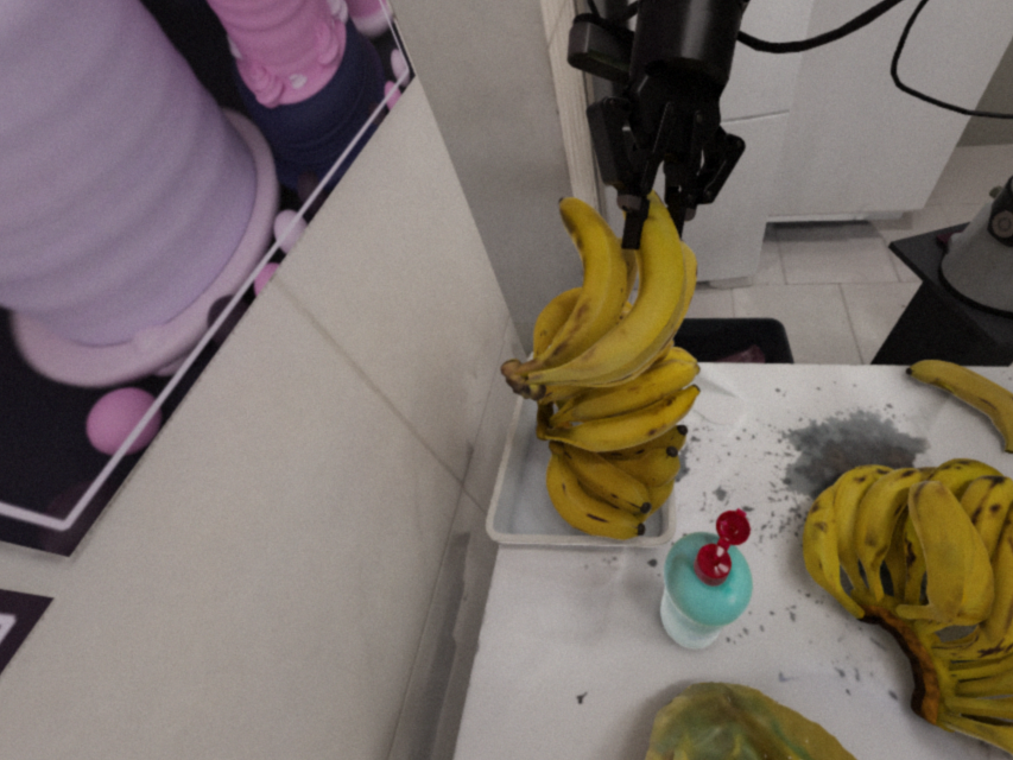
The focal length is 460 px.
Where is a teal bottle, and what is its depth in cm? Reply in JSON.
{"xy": [726, 602], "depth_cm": 32.3}
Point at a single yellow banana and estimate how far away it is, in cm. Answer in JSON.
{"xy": [1011, 423], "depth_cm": 54.8}
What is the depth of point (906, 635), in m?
0.425
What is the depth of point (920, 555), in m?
0.430
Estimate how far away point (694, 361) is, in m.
0.545
